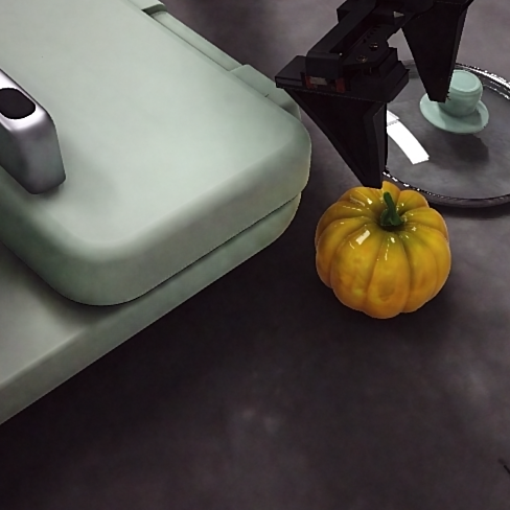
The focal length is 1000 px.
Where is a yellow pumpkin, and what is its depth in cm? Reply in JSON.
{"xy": [398, 246], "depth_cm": 56.6}
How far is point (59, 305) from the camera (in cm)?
49.4
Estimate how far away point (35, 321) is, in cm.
48.5
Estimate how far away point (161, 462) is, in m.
0.505
